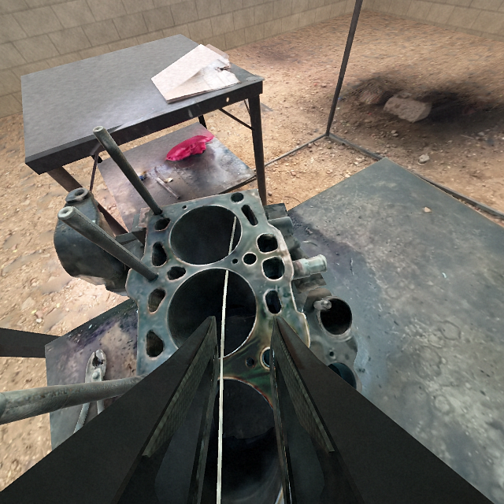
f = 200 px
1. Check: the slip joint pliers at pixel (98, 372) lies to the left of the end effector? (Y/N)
Y
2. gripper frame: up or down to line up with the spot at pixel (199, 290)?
Go down.
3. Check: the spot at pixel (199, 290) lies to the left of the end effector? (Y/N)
Y
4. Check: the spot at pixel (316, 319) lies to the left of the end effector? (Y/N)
N
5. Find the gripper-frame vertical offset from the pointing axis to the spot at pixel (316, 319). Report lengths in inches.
Move 3.0 inches down.
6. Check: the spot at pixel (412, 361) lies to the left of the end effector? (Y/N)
N
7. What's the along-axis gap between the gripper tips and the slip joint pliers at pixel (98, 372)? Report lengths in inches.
The slip joint pliers at pixel (98, 372): 6.8 inches.
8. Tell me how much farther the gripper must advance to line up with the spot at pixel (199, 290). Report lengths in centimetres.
Estimated 10.8 centimetres.
